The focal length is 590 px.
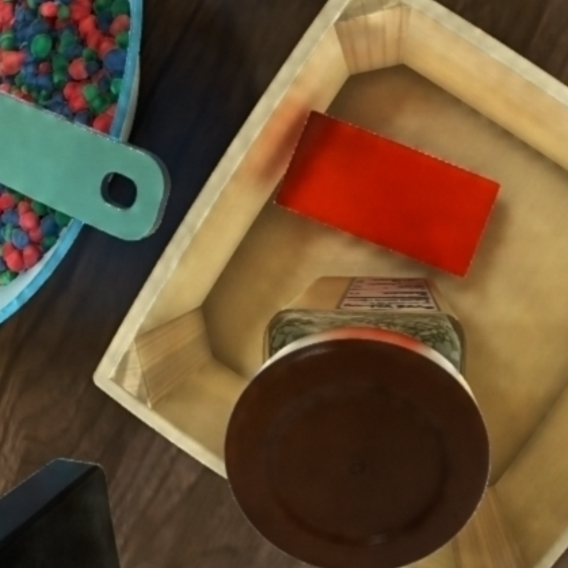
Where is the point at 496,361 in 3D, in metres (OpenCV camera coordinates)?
(0.071, 0.028, 0.191)

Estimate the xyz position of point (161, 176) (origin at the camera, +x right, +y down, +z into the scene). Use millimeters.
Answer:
(-28, -24, 133)

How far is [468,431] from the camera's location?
90 mm

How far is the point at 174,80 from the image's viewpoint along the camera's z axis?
202 mm

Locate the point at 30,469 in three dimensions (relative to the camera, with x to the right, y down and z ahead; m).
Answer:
(-0.111, 0.082, 0.234)

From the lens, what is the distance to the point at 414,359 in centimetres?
9.1

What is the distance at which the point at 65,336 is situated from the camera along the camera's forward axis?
0.222 metres

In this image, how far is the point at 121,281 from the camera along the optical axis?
8.45 inches

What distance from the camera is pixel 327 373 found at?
0.093 metres

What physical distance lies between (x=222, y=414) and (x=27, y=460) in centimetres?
11.7

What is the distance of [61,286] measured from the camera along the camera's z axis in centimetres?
22.0

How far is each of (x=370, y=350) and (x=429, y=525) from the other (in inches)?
1.30

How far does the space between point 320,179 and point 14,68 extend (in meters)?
0.101

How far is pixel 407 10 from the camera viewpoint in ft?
0.427

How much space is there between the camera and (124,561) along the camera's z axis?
23.1 cm

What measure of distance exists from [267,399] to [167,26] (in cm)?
15.9
